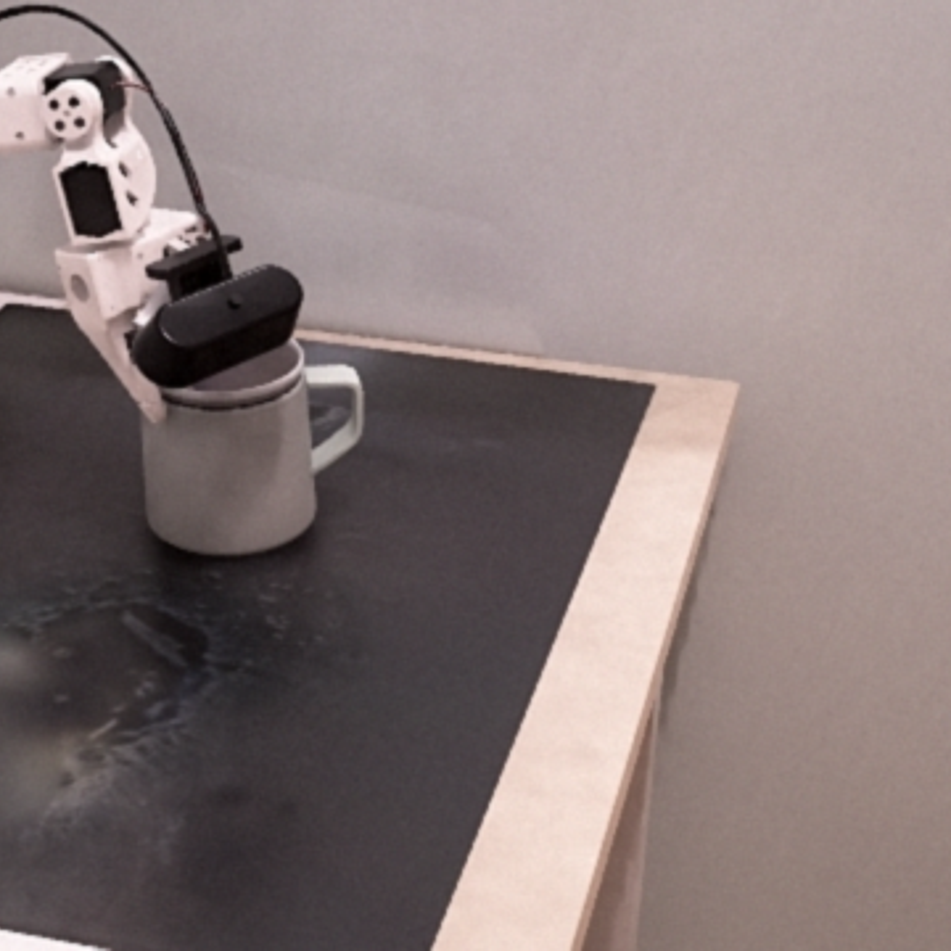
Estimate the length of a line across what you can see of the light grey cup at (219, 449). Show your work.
Physical size ≈ 11.3 cm
Opposite edges: (143, 454), (356, 441)
Size in the image = √((356 - 143)² + (454 - 441)²) = 213 px
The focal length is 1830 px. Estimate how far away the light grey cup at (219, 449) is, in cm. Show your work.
Distance = focal length × physical size / size in the image = 1830 × 11.3 / 213 = 97.1 cm
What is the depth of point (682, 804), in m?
1.36
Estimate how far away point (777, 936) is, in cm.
139.1
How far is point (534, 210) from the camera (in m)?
1.19
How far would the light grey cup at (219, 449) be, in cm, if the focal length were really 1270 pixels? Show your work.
Distance = focal length × physical size / size in the image = 1270 × 11.3 / 213 = 67.4 cm
